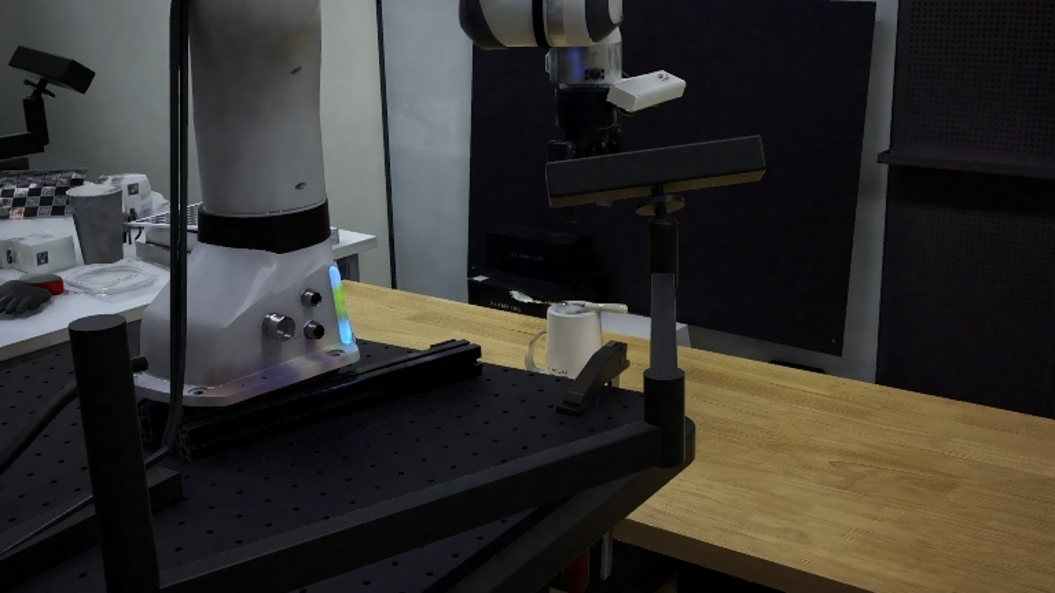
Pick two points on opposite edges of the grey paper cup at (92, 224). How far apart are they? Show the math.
True span ≈ 8.1 cm
Opposite edges: (74, 224), (122, 224)
Span in the image = 122 - 74 = 48 px
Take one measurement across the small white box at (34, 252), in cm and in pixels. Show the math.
True span ≈ 10.5 cm
Opposite edges: (12, 256), (73, 247)
Span in the image = √((73 - 12)² + (256 - 247)²) = 62 px
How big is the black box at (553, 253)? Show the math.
True span ≈ 22.0 cm
Opposite edges: (486, 244), (593, 259)
Span in the image = √((593 - 486)² + (259 - 244)²) = 108 px
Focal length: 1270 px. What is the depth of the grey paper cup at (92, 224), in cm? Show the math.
Depth = focal length × true span / span in the image = 1270 × 8.1 / 48 = 214.3 cm
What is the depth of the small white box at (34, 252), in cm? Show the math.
Depth = focal length × true span / span in the image = 1270 × 10.5 / 62 = 215.1 cm
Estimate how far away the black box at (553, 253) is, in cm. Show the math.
Depth = focal length × true span / span in the image = 1270 × 22.0 / 108 = 258.7 cm
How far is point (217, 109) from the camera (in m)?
1.07
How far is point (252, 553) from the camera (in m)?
0.65
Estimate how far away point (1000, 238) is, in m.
2.10
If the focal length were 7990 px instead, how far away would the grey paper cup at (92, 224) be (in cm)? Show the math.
Depth = focal length × true span / span in the image = 7990 × 8.1 / 48 = 1348.3 cm
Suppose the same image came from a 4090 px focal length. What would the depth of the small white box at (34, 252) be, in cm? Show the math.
Depth = focal length × true span / span in the image = 4090 × 10.5 / 62 = 692.7 cm
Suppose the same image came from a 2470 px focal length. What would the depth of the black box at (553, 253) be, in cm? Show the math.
Depth = focal length × true span / span in the image = 2470 × 22.0 / 108 = 503.1 cm
